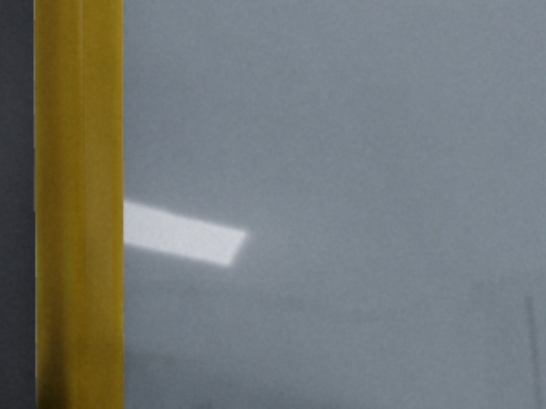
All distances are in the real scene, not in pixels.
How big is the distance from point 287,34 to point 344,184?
0.054ft

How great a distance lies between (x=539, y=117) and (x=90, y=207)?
7.0 centimetres

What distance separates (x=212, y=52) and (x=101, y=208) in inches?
0.75

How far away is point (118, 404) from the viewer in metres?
0.112

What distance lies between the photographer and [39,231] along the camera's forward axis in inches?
4.39

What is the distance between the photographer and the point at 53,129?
0.110 m

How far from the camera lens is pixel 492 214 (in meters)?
0.154

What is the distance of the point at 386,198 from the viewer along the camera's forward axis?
0.139 m

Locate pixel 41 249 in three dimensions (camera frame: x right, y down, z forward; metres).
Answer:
(-0.019, 0.004, 0.111)

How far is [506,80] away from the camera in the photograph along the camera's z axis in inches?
6.09

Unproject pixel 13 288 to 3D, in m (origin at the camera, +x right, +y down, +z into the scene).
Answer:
(-0.034, 0.011, 0.182)

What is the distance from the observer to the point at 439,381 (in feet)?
0.484

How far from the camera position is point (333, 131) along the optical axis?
0.436 feet

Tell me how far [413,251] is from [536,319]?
0.027 m

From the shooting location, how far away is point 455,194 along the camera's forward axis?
14.8 centimetres

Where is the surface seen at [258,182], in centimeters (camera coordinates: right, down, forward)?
(-0.1, -0.2, 12.5)

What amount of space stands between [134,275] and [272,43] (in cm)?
2.6
